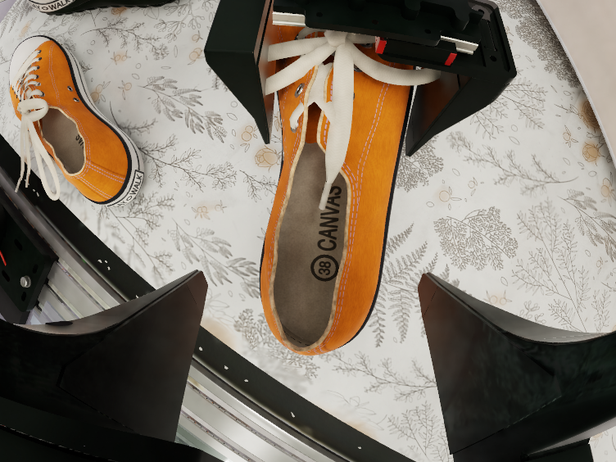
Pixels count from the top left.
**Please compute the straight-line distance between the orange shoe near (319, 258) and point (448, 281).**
0.138 meters

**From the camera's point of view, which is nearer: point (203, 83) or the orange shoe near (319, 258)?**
the orange shoe near (319, 258)

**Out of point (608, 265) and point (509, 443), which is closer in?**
point (509, 443)

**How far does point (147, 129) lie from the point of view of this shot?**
0.324 meters

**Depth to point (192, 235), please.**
0.316 meters

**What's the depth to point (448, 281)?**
0.293 meters

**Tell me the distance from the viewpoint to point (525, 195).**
0.288 meters

